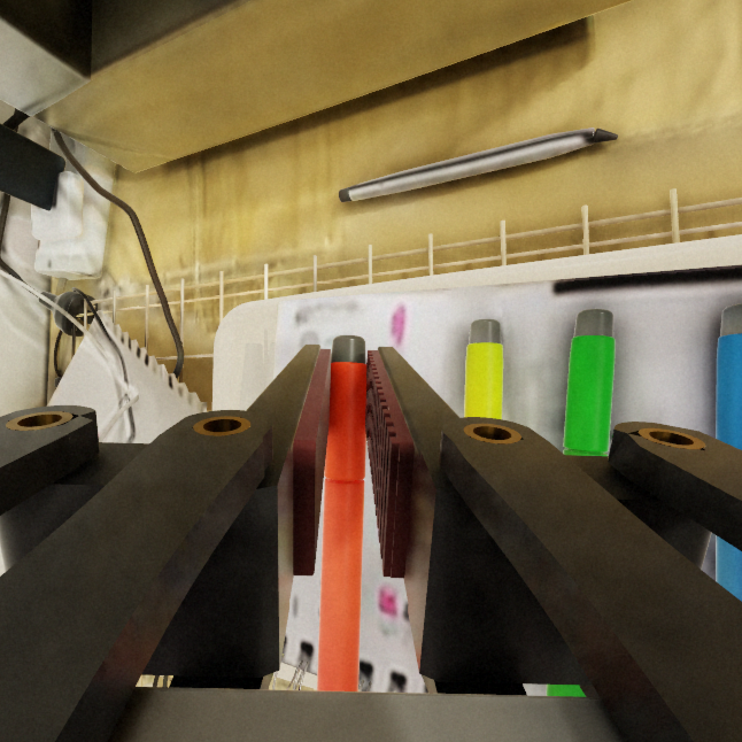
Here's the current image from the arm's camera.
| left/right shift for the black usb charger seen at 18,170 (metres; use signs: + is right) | -0.232 |
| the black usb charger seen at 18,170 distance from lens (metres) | 0.315 |
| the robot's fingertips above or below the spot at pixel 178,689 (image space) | above |
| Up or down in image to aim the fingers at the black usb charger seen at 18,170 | up |
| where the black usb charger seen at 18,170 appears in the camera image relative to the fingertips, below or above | above |
